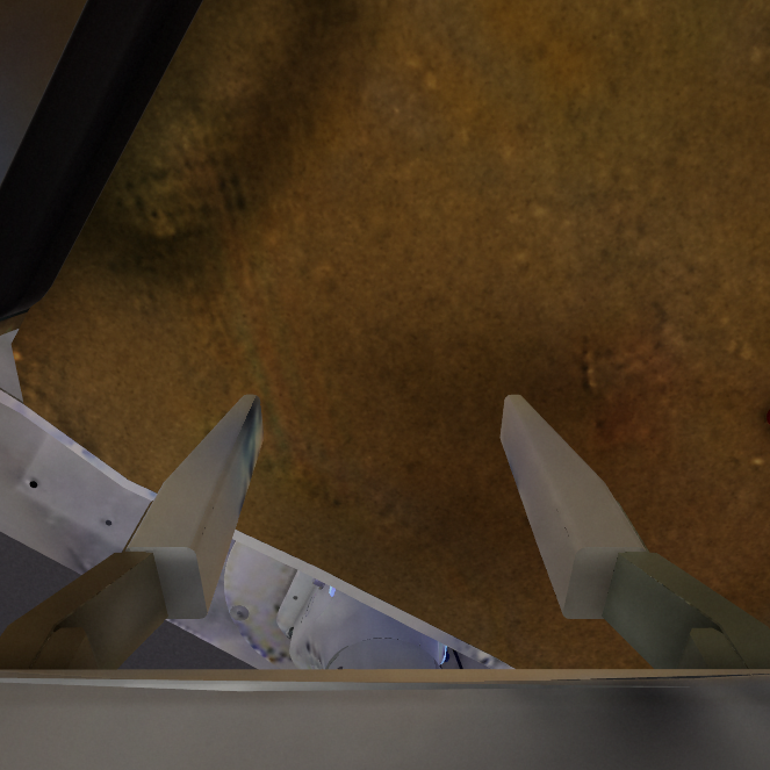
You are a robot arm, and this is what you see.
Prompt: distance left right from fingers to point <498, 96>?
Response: 0.071 m to the right.

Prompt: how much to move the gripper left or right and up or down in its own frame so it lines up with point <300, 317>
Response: To line the gripper up with point <300, 317> in its own frame, it should move 0.053 m to the left and 0.042 m down.

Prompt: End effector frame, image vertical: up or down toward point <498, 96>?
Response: Nudge it up.

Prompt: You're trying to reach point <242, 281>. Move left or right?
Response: Left, as far as I can tell.

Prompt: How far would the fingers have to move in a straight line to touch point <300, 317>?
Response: Roughly 0.198 m.

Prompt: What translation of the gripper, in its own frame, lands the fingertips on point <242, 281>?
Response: Move the gripper 0.091 m to the left, 0.018 m down and 0.190 m forward.

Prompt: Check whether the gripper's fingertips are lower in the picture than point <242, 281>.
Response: Yes.

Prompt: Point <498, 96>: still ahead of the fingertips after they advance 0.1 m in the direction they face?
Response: yes

